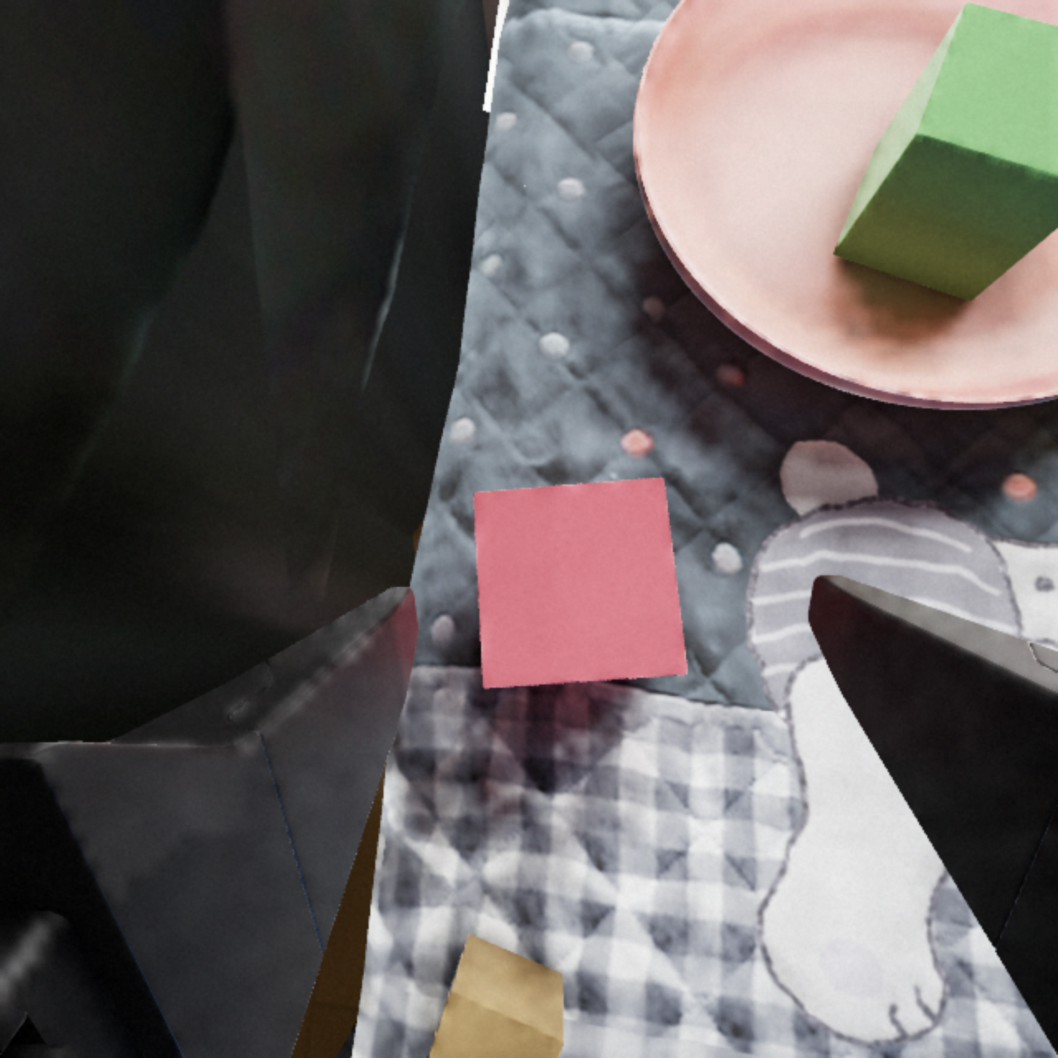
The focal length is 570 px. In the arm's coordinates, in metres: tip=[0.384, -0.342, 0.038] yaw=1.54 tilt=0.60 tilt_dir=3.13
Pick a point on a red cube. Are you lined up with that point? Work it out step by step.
Red cube: pixel (619, 617)
Going straight down, the gripper lands at: (599, 615)
Gap right in the picture: about 0.004 m
Gap up in the picture: about 0.000 m
Picture right, in the arm's axes = (cos(yaw), sin(yaw)) = (cos(1.54), sin(1.54)) = (0.031, 1.000)
Picture up, in the arm's axes = (-sin(yaw), cos(yaw)) = (-1.000, 0.031)
Move = gap right * picture right + gap up * picture up = 0.004 * (0.031, 1.000) + 0.000 * (-1.000, 0.031) = (0.000, 0.004) m
New position = tip + move = (0.384, -0.342) + (0.000, 0.004) = (0.384, -0.338) m
Length of the move = sqrt(0.000^2 + 0.004^2) = 0.004 m
Lined up (within 0.02 m)? 0.004 < 0.02, so yes
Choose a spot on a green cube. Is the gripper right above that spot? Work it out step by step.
Green cube: pixel (972, 225)
Going straight down, the gripper lands at: (599, 615)
Gap right in the picture: about 0.119 m
Gap up in the picture: about 0.116 m
Picture right, in the arm's axes = (cos(yaw), sin(yaw)) = (cos(1.54), sin(1.54)) = (0.031, 1.000)
Picture up, in the arm's axes = (-sin(yaw), cos(yaw)) = (-1.000, 0.031)
Move = gap right * picture right + gap up * picture up = 0.119 * (0.031, 1.000) + 0.116 * (-1.000, 0.031) = (-0.112, 0.123) m
New position = tip + move = (0.384, -0.342) + (-0.112, 0.123) = (0.272, -0.219) m
Length of the move = sqrt((-0.112)^2 + 0.123^2) = 0.166 m
Lined up (within 0.02 m)? 0.166 >= 0.02, so no
